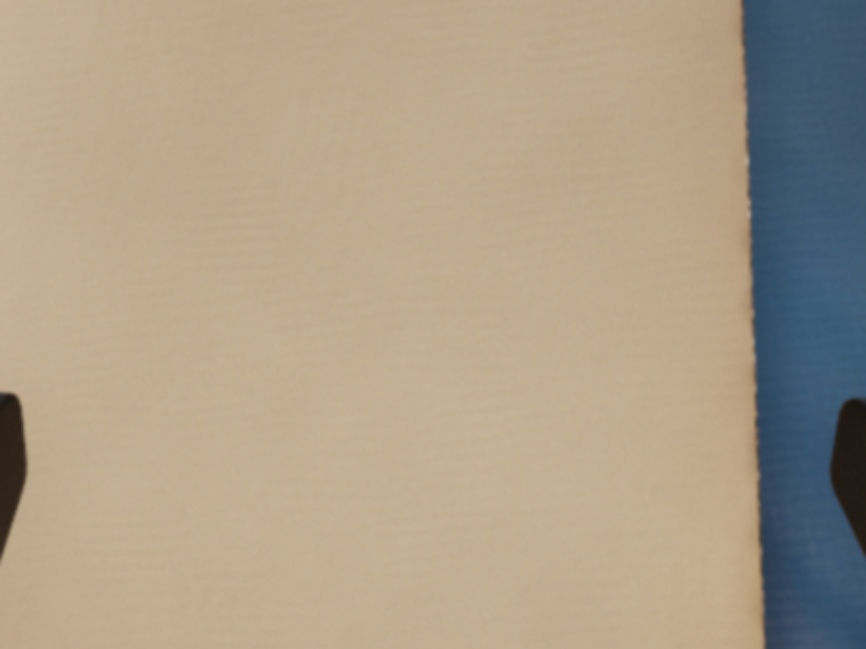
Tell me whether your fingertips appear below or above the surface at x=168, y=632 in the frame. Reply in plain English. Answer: In the frame, the fingertips are above the surface at x=168, y=632.
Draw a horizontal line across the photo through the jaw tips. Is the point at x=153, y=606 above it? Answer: No.
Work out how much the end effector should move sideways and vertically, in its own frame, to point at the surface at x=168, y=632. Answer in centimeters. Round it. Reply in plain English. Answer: The sideways and vertical offset from the gripper's axis to the surface at x=168, y=632 is 3 centimeters left and 4 centimeters down.
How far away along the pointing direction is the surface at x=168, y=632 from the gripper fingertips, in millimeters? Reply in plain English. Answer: Along where the gripper points, the separation between its tips and the surface at x=168, y=632 is 15 millimeters.
